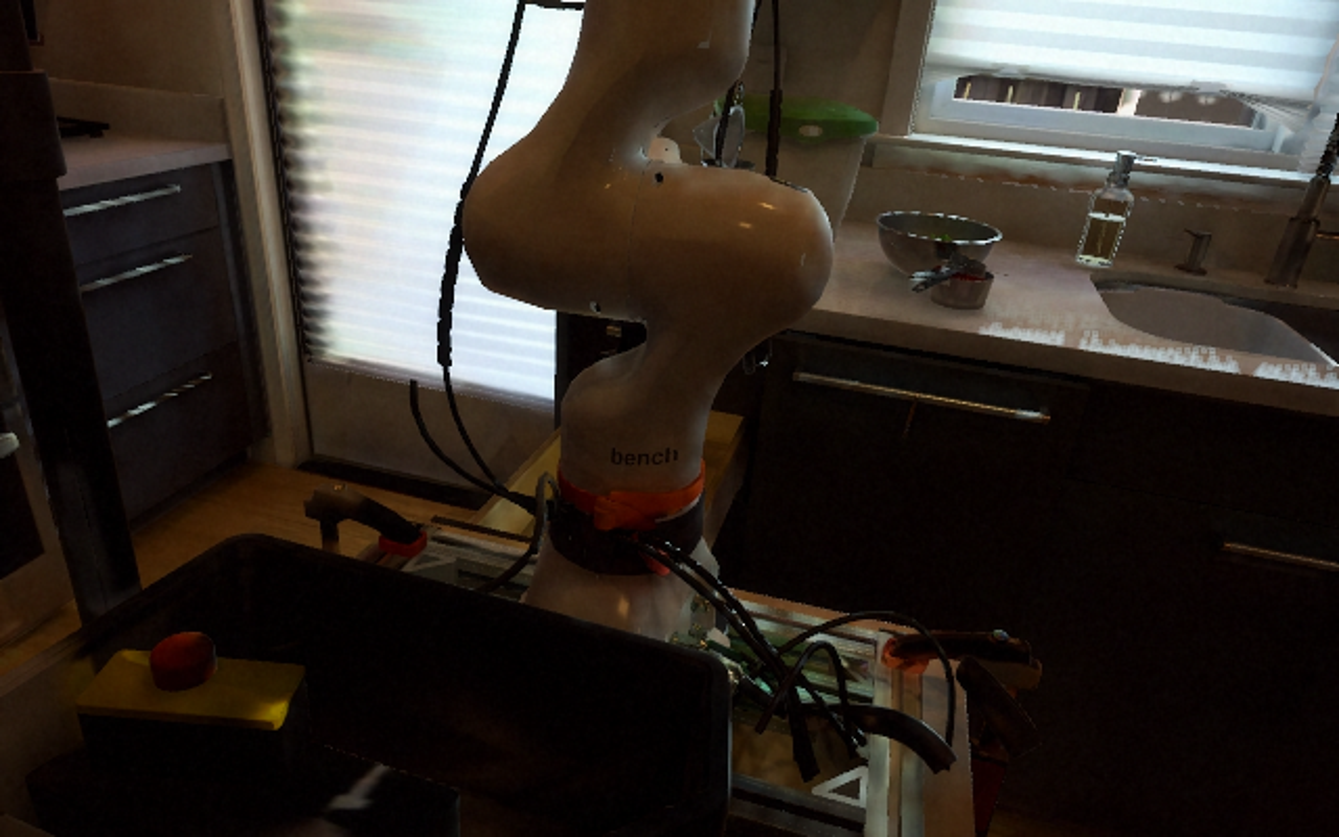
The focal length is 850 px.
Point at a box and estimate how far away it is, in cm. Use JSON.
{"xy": [212, 735], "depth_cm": 43.8}
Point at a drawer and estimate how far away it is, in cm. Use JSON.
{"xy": [105, 229], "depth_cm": 180.4}
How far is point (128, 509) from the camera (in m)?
1.990
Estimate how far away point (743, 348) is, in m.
0.576
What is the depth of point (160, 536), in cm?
212.1
